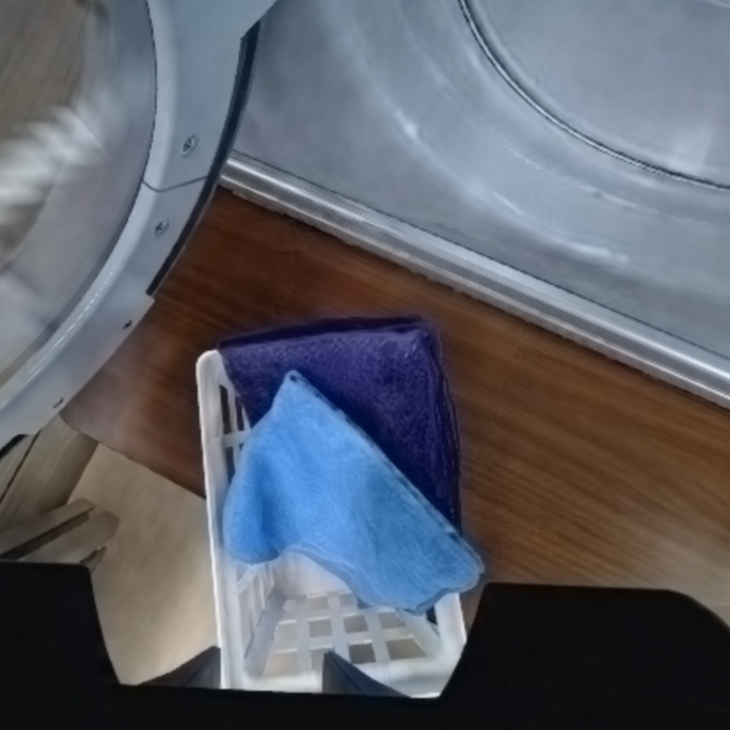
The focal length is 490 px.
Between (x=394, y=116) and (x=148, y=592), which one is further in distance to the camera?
(x=148, y=592)

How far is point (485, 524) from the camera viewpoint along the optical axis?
0.296 m

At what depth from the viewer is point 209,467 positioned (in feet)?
0.709

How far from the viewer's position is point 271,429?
21.1 centimetres

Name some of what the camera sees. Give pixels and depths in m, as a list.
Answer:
- blue cloth (326,485): 0.215 m

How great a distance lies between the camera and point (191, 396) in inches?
10.79

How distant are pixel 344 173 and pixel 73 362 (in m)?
0.151

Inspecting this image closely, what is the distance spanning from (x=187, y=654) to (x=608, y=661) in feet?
1.405

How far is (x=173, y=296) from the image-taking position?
275mm

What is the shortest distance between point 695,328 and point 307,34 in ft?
0.723

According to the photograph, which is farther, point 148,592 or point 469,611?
point 148,592

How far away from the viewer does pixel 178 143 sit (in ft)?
0.396

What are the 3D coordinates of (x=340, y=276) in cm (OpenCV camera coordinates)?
(-2.1, -5.7, 29.2)

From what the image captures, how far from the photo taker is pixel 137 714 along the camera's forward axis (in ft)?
0.106

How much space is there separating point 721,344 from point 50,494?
1.372 ft

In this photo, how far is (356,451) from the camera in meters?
0.195

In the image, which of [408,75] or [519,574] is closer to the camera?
[408,75]

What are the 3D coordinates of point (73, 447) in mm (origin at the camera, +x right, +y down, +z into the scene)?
(-224, 59, 338)
